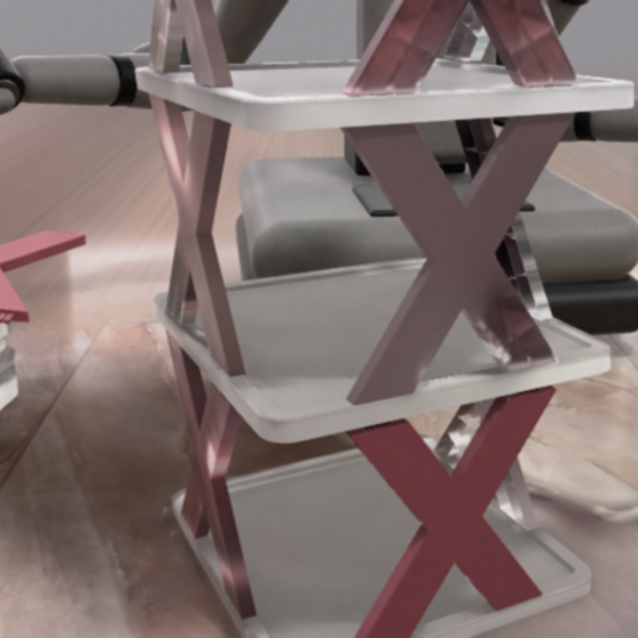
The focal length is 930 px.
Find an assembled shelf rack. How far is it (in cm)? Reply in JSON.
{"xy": [483, 326], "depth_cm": 59.4}
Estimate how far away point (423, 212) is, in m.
0.55
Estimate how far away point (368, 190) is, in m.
1.18
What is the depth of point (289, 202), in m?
1.14
